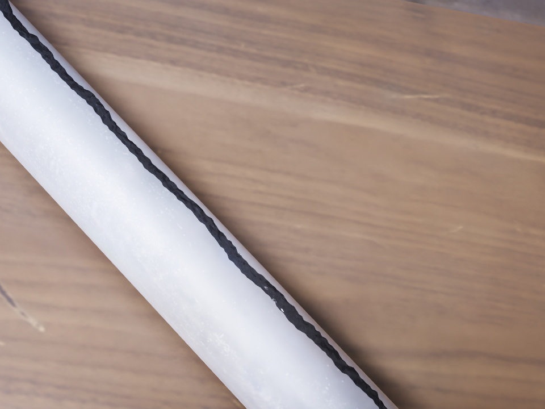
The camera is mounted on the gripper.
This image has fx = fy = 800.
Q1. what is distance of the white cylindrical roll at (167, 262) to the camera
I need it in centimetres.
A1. 32.0 cm

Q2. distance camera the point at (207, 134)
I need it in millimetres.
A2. 388 mm

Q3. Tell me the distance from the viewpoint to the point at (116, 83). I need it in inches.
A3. 15.3 in

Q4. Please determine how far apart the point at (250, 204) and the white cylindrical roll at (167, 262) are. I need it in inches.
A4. 2.8 in

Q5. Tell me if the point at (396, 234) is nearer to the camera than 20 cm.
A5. no

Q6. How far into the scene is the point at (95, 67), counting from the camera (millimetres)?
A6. 388 mm

